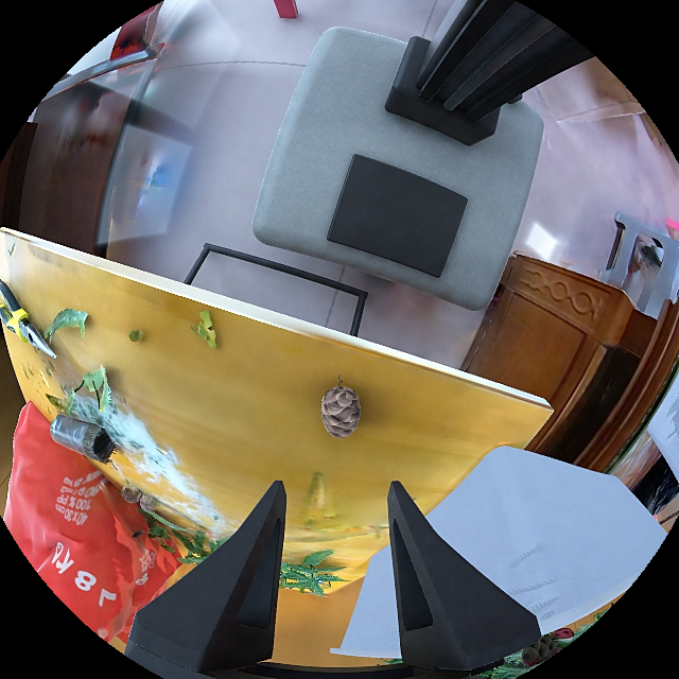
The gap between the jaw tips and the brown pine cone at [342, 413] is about 4 centimetres.
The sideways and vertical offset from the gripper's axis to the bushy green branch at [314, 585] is 3 centimetres to the left and 30 centimetres down.
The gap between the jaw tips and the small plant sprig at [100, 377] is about 18 centimetres.
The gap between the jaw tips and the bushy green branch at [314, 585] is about 30 centimetres.
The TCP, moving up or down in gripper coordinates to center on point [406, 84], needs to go 31 centimetres up.
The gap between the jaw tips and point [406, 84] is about 42 centimetres.
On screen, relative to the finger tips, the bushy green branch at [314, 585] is lower.
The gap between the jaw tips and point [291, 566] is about 30 centimetres.
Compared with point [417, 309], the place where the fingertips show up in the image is lower.
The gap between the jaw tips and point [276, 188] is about 41 centimetres.
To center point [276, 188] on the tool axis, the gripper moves 10 centimetres to the left and 16 centimetres up.
